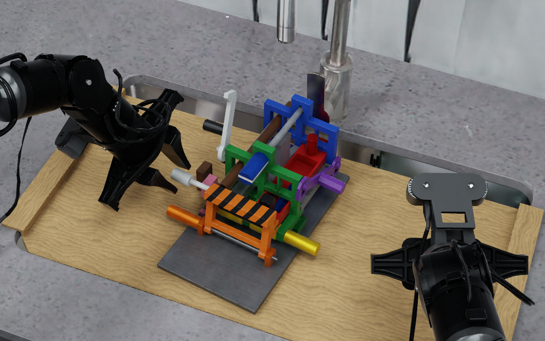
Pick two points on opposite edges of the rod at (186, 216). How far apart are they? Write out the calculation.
Actual span ≈ 4.7 cm
Edges: (167, 208), (198, 222)
Apparent span = √((198 - 167)² + (222 - 208)²) = 34 px
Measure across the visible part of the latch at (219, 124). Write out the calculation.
Actual span ≈ 3.8 cm
Edges: (203, 122), (231, 126)
Apparent span = √((231 - 203)² + (126 - 122)²) = 28 px
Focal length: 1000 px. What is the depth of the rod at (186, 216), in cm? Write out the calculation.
Distance = focal length · actual span / apparent span = 1000 · 4.7 / 34 = 138.2 cm
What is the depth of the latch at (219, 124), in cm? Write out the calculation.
Distance = focal length · actual span / apparent span = 1000 · 3.8 / 28 = 135.7 cm
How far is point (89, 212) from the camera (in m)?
1.340
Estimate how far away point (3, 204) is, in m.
1.334
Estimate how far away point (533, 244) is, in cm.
131.0
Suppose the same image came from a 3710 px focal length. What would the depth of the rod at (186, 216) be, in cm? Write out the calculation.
Distance = focal length · actual span / apparent span = 3710 · 4.7 / 34 = 512.9 cm
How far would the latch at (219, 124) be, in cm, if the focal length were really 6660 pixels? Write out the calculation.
Distance = focal length · actual span / apparent span = 6660 · 3.8 / 28 = 903.9 cm
